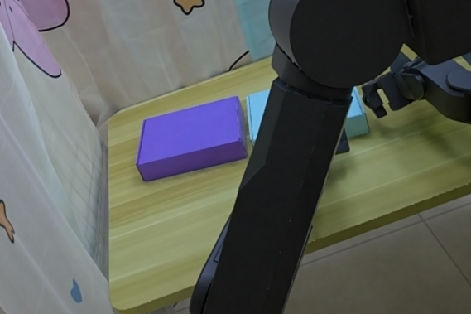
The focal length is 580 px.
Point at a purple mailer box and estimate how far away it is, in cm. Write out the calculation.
Location: (202, 134)
Opposite edges: (137, 151), (245, 126)
Size in the image = sqrt((245 - 137)^2 + (151 - 126)^2) = 111 px
True size ≈ 23.4 cm
Distance = focal length * true size / size in the image = 580 * 23.4 / 111 = 122.3 cm
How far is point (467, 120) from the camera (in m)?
0.93
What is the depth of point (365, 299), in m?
1.65
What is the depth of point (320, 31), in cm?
57.2
